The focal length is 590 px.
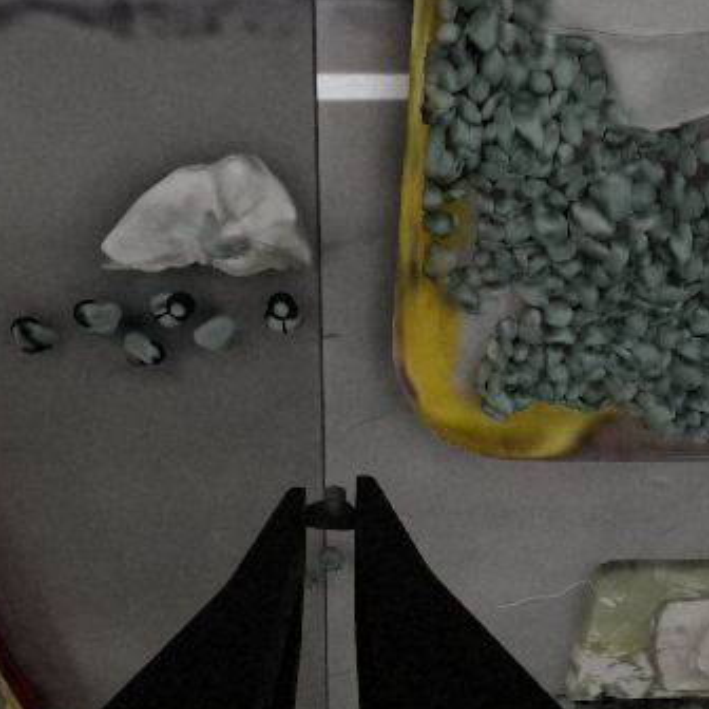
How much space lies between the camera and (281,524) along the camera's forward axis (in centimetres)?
9.6

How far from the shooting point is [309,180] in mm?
149

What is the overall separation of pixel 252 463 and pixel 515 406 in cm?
8.4

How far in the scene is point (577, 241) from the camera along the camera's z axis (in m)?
0.150

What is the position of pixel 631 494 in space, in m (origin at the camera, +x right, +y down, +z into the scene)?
(0.092, 0.045, 0.204)

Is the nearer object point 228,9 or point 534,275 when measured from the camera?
point 228,9

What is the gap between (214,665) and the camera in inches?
2.51

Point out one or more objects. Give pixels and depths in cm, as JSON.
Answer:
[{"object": "yellow tray", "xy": [431, 326], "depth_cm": 16.7}, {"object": "green rectangular packet", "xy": [615, 638], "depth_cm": 23.2}]

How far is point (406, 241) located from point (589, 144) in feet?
0.167

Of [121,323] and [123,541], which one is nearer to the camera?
[121,323]

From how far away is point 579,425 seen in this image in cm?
18.2

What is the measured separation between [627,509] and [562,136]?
0.131 metres

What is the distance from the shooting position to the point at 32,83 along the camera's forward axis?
5.32 inches

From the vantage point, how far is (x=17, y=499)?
0.197m

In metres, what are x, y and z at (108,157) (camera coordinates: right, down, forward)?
(-0.062, -0.051, 0.144)

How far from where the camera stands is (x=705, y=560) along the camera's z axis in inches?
8.62

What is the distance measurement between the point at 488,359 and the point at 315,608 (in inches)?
4.64
